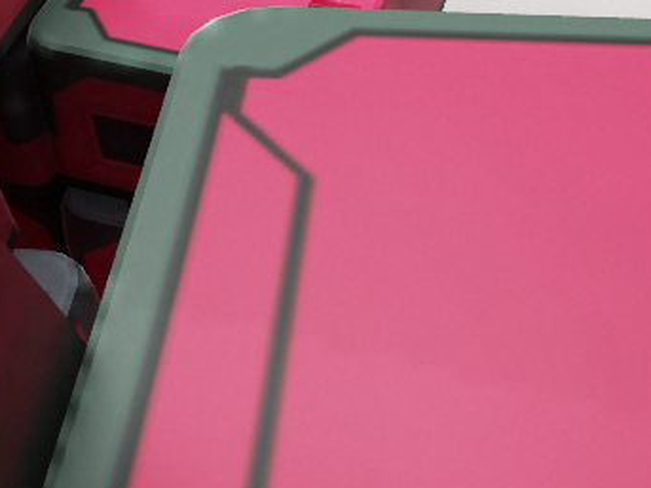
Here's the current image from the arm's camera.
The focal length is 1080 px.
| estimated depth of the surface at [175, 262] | 3.8 in. |
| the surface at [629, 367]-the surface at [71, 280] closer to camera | The surface at [629, 367]. |
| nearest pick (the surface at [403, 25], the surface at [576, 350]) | The surface at [576, 350]. |
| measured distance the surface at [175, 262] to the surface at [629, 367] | 1.6 in. |
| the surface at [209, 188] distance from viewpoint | 4.0 in. |
